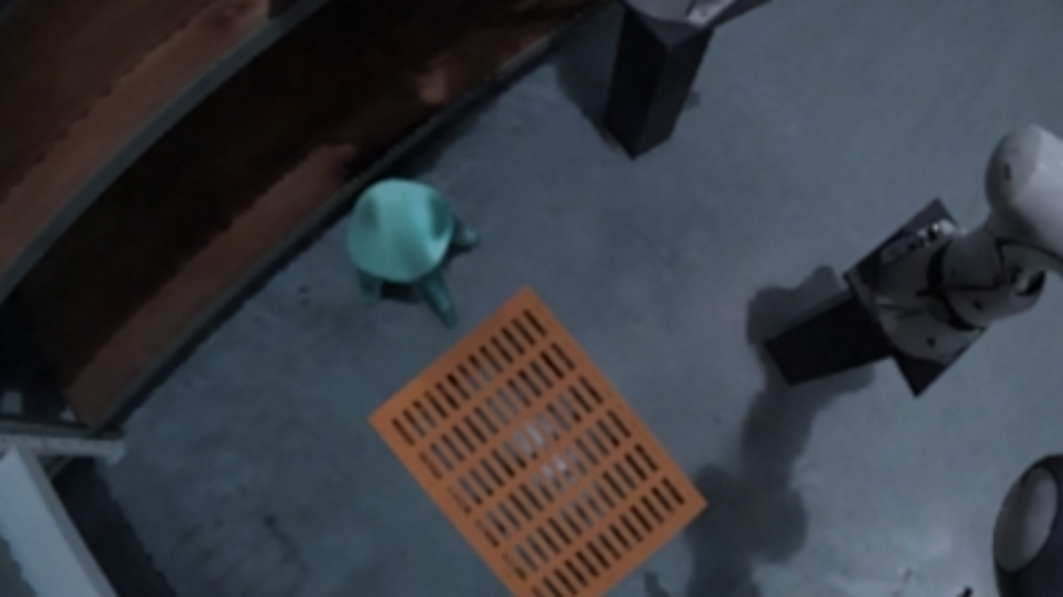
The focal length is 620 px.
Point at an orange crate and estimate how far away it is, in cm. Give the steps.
Location: (386, 425)
Opposite edges: (447, 351), (630, 571)
Span in the image = sqrt((630 - 447)**2 + (571 - 351)**2) = 286 px
True span ~ 46.0 cm
Distance = focal length * true span / span in the image = 620 * 46.0 / 286 = 99.7 cm
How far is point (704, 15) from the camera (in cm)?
77.9
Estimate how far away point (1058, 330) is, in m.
1.10
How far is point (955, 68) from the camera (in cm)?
123.2
